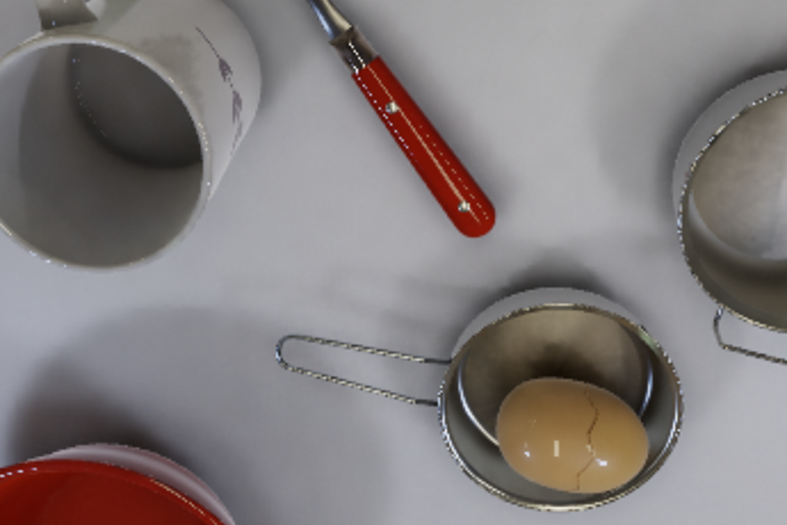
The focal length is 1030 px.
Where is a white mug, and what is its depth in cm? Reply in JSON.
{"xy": [94, 87], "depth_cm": 41.6}
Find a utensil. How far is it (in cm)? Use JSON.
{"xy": [461, 197], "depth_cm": 41.0}
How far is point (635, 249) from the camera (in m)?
0.425
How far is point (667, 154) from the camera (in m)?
0.411
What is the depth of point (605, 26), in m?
0.397
